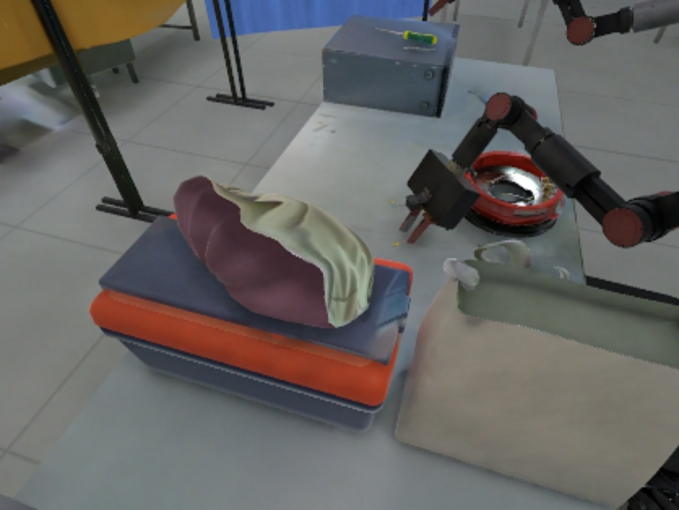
Q: how far between the beige tote bag at (583, 387) and pixel (392, 47)
I need it in cm. Just the number.
A: 107.6
Q: So how far away from us is the beige tote bag at (583, 387) in this picture in cm? Just the number.
A: 43.4
Q: Estimate the distance between the camera and the grey box at (369, 73). I need it in cm. Just the number.
A: 118.4
Q: How far into the scene is pixel (315, 306), counting from the camera in cm? Just the number.
A: 42.1
Q: How far off is pixel (588, 179) from the grey box at (369, 73) in cm? Just the number.
A: 76.8
Q: How far into the scene is pixel (223, 257), counting from the camera in cm? Just the number.
A: 46.2
